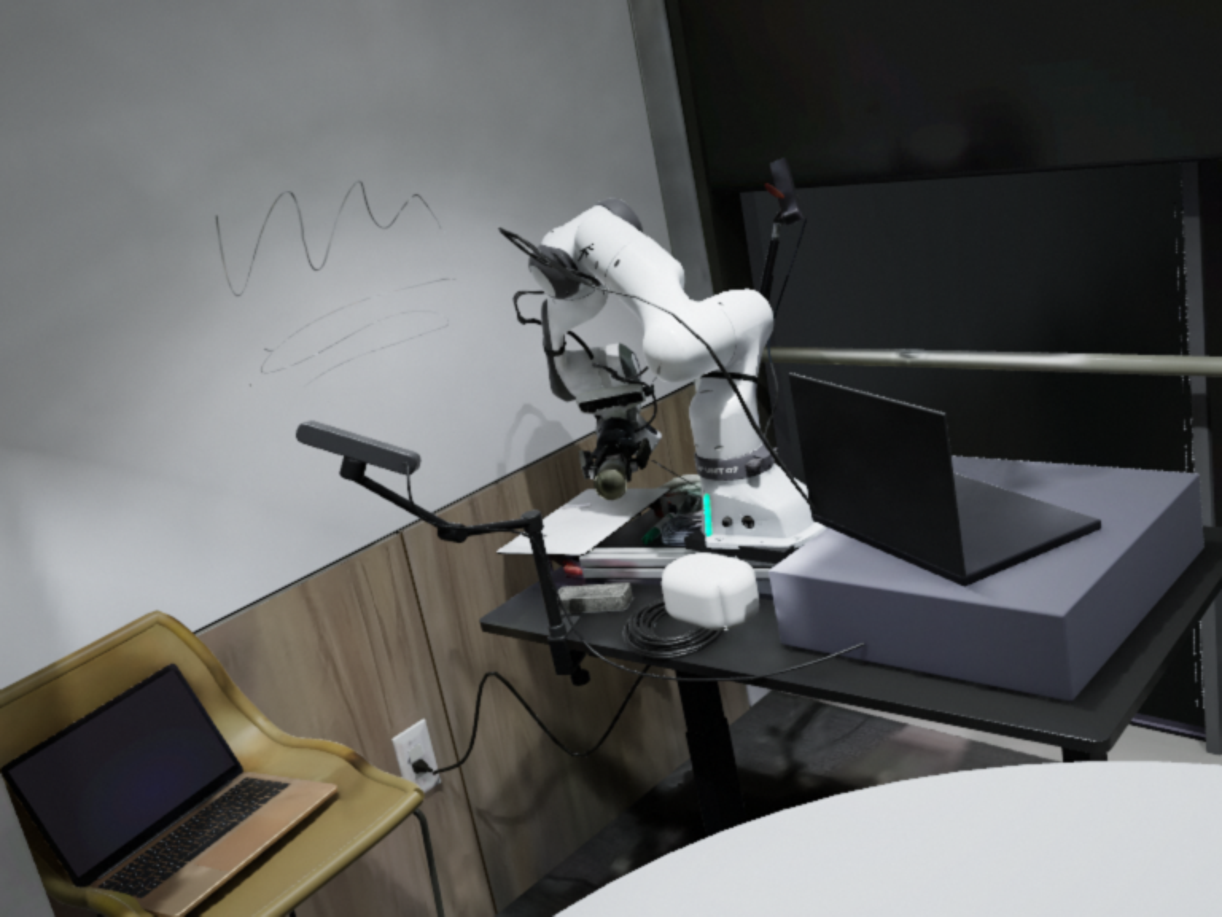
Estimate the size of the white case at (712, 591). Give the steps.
Real size ≈ 14.3 cm
Opposite edges: (663, 591), (756, 591)
Size in pixels = 756 - 663 = 93 px
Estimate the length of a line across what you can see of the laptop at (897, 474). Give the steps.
Real size ≈ 41.3 cm
Opposite edges: (797, 431), (1060, 545)
Size in pixels = √((1060 - 797)² + (545 - 431)²) = 287 px
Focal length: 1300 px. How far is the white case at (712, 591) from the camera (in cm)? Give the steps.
Depth = focal length × real size / size in pixels = 1300 × 14.3 / 93 = 199.9 cm
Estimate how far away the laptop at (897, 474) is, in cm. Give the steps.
Depth = focal length × real size / size in pixels = 1300 × 41.3 / 287 = 187.1 cm
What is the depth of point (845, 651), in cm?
178.7
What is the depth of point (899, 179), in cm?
277.4
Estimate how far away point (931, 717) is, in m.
1.66
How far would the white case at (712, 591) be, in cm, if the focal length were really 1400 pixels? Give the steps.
Depth = focal length × real size / size in pixels = 1400 × 14.3 / 93 = 215.3 cm
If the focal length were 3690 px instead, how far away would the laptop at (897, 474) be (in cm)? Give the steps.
Depth = focal length × real size / size in pixels = 3690 × 41.3 / 287 = 531.0 cm
